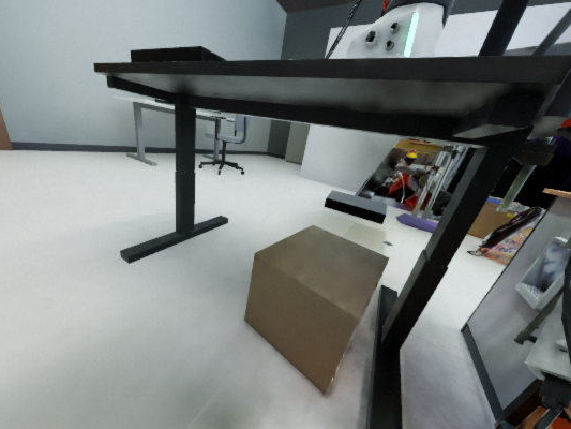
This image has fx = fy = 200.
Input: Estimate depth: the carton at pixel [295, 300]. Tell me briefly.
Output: About 51.4 centimeters.
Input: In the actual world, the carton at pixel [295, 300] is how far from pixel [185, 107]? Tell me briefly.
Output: Approximately 85.2 centimeters.
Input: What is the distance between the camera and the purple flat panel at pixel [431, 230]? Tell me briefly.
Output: Maybe 195.6 centimeters.
